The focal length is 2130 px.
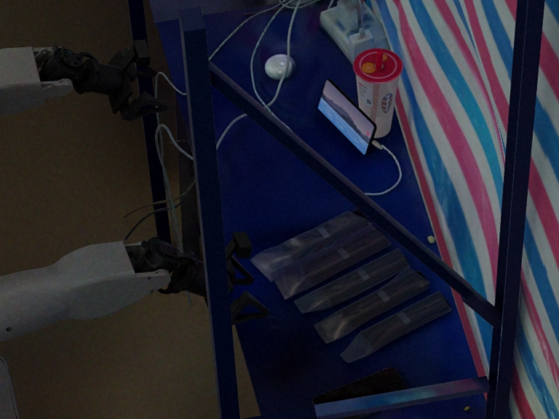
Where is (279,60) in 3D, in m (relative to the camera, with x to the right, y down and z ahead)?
(-0.001, -0.297, 4.233)

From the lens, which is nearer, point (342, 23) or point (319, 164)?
point (319, 164)

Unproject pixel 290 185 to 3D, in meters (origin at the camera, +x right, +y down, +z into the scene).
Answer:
(0.020, -0.045, 4.054)

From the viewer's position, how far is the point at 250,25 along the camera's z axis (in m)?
4.338

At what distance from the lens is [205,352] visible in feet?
15.553

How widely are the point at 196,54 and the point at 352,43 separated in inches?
55.61

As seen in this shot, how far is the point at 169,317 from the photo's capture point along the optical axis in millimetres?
4808

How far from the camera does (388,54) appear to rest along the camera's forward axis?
13.229 ft

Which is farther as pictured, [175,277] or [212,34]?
[212,34]

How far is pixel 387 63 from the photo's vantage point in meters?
4.016

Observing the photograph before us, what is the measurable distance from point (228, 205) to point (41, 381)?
891mm

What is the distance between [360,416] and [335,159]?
0.606 metres

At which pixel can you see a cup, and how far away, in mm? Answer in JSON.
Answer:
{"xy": [380, 86], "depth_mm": 3996}

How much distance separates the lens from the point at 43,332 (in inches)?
188.73

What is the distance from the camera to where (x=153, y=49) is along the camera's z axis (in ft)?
17.589

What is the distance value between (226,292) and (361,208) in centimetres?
24.7

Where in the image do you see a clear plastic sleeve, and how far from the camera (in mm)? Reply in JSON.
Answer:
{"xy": [355, 224], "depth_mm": 3961}

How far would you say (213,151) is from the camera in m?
2.944

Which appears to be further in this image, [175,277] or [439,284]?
[439,284]
